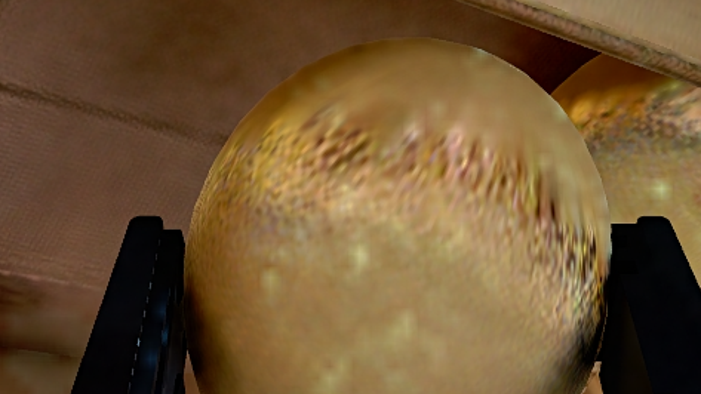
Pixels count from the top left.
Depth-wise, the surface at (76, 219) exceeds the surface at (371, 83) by three inches.
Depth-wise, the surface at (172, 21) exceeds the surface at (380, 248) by three inches.
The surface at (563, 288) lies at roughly four inches from the camera.
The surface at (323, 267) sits four inches from the camera.
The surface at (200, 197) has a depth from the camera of five inches.
